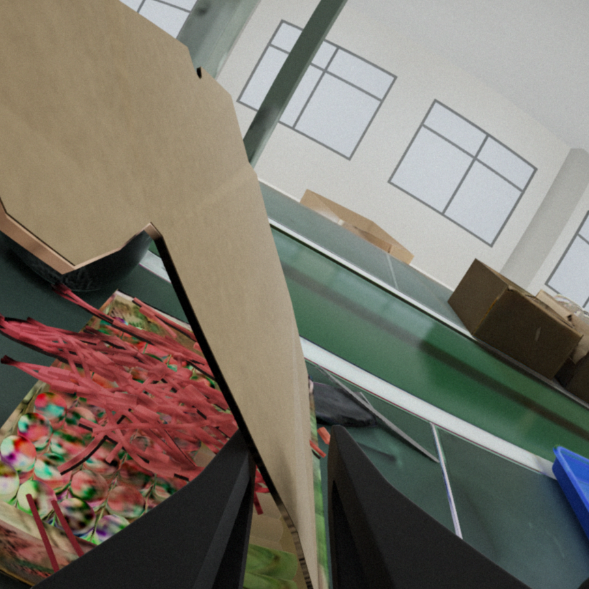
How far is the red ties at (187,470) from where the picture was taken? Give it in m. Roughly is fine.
0.13 m from the camera.

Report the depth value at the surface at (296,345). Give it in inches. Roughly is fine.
Looks like 9 in.

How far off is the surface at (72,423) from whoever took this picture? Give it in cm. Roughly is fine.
It's about 14 cm away.

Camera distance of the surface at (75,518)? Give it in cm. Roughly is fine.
The surface at (75,518) sits about 11 cm away.

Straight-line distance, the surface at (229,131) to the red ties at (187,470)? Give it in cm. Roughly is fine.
roughly 13 cm

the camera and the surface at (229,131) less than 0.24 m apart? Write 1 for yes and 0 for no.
1

